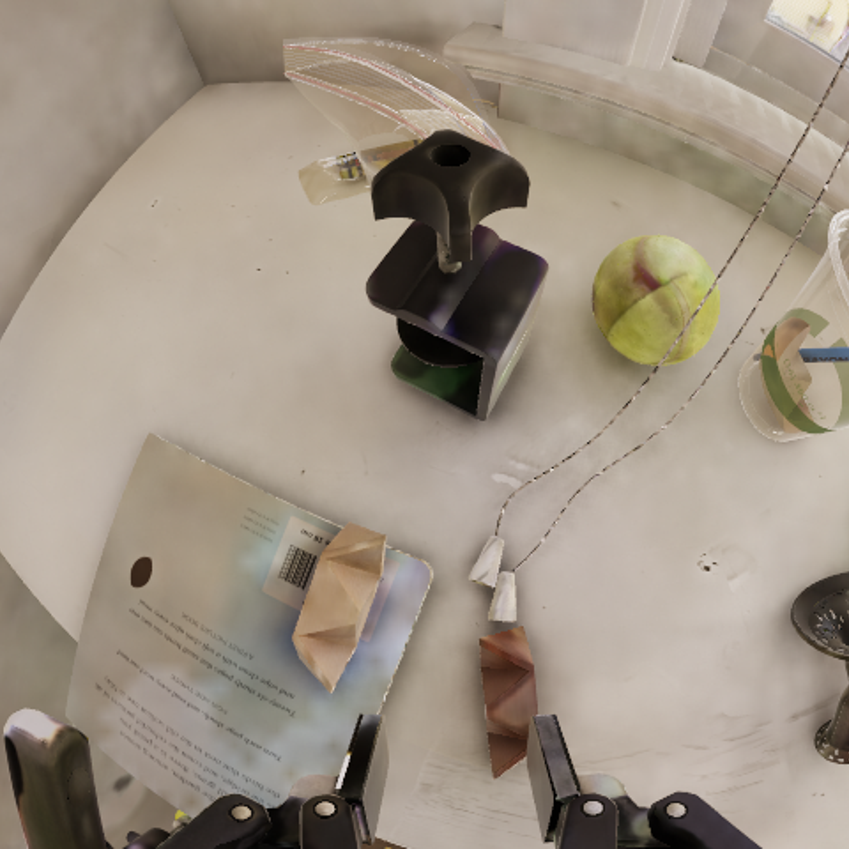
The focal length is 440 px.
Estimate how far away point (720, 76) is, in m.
0.205
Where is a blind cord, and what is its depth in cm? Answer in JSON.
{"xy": [497, 609], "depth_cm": 17.1}
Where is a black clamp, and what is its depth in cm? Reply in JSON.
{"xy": [441, 305], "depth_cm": 14.1}
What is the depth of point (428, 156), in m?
0.099
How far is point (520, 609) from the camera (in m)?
0.181
